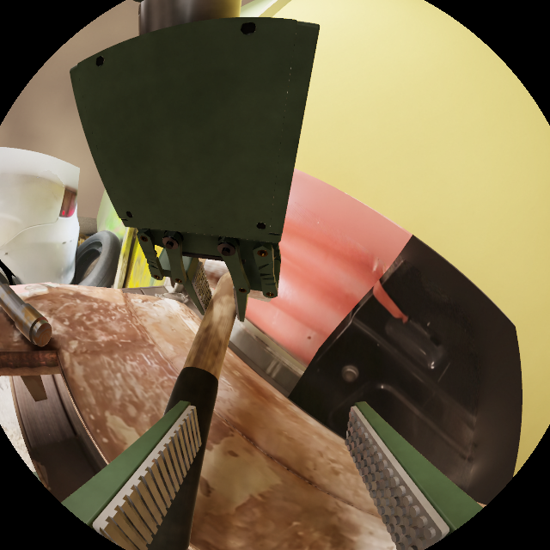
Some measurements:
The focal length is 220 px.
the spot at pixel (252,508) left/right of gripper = left
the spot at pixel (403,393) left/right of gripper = right
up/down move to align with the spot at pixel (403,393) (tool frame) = down by 5.8 in
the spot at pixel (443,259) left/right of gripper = right
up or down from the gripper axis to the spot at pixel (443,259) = up
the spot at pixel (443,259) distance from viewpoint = 12.7 in
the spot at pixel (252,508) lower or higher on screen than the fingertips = lower
